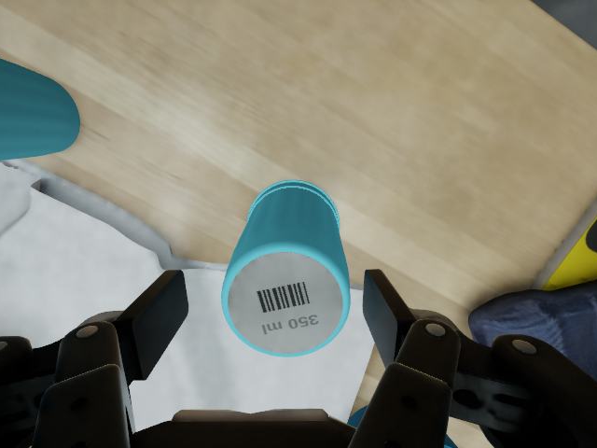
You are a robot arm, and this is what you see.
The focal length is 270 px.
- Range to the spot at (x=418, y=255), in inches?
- 9.0 inches.
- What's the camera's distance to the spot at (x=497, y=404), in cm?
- 6.5 centimetres.
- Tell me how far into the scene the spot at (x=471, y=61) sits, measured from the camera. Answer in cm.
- 18.9 centimetres.
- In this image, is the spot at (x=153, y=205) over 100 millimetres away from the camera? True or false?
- True.
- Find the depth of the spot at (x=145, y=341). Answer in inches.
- 3.4 inches.
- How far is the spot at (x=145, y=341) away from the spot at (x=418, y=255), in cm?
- 20.6 centimetres.
